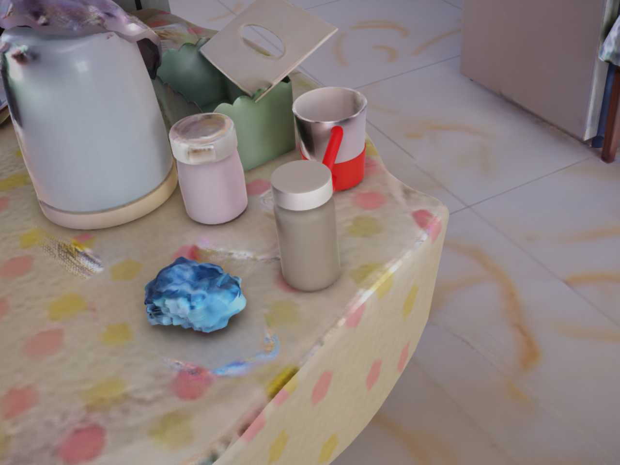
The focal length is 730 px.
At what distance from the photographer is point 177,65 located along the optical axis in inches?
34.30

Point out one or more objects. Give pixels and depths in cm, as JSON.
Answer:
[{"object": "mug", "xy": [335, 127], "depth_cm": 69.5}, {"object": "small pink jar", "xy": [218, 191], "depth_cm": 69.7}, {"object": "electric kettle", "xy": [64, 89], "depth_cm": 65.2}]

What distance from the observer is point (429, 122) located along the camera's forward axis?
7.771 ft

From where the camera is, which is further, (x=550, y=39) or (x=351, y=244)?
(x=550, y=39)

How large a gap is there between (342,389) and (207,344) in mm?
130

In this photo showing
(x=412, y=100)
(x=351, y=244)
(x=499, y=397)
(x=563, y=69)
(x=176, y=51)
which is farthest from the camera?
(x=412, y=100)

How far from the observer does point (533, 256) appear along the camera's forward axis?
5.936 feet

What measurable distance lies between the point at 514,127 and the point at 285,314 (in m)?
1.85

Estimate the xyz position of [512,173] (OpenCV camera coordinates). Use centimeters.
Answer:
(58.0, -17.0, 210.2)

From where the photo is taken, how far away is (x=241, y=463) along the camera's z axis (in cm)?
53.5

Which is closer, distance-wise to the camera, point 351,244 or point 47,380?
point 47,380

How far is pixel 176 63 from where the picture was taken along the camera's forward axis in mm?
870

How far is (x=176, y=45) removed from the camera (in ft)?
3.45

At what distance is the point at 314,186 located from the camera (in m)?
0.58

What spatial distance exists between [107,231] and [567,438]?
40.60 inches

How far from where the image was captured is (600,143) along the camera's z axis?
215.4 centimetres

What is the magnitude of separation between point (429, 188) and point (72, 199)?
4.856 feet

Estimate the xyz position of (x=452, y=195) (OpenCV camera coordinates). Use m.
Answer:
(0.396, -0.103, 2.042)
